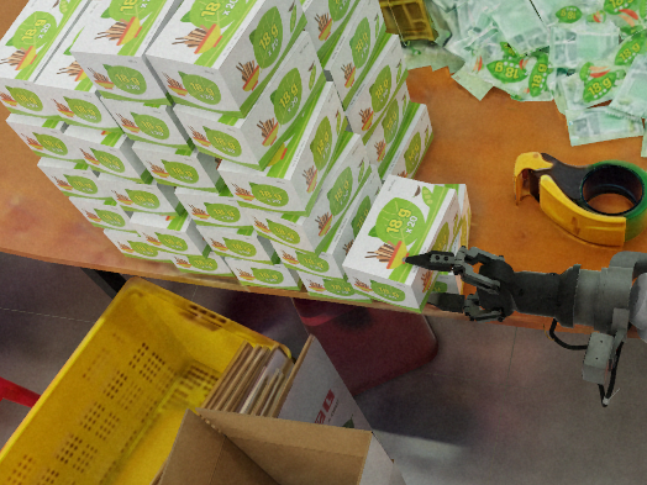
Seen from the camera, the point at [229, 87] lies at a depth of 30.4 inches.
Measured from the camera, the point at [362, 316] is 60.2 inches away.
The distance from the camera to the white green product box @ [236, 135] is 32.2 inches.
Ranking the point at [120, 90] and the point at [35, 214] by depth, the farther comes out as the point at [35, 214].
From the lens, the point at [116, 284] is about 71.0 inches away.
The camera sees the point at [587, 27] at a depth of 46.7 inches.
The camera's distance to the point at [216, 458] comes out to 37.0 inches.
